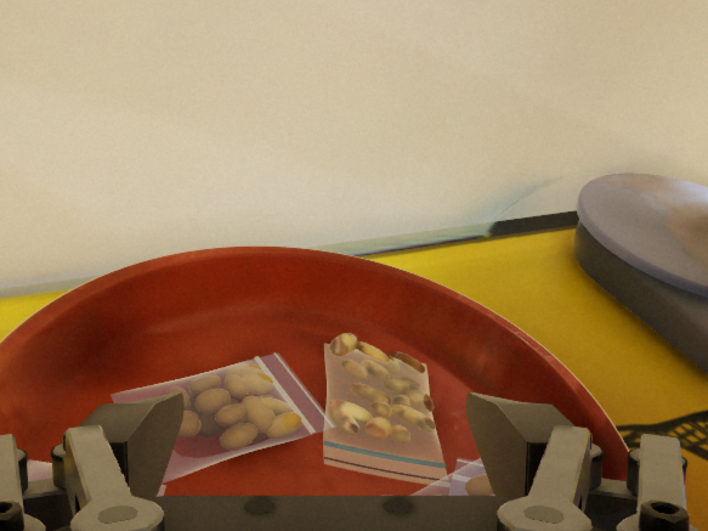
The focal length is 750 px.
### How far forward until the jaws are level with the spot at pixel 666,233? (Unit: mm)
about 251 millimetres

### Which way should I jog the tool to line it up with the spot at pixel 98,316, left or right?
left

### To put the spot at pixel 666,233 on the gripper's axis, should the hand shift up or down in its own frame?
up

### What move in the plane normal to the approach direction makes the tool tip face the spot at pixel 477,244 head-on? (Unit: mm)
right by 97 millimetres / up by 16 millimetres

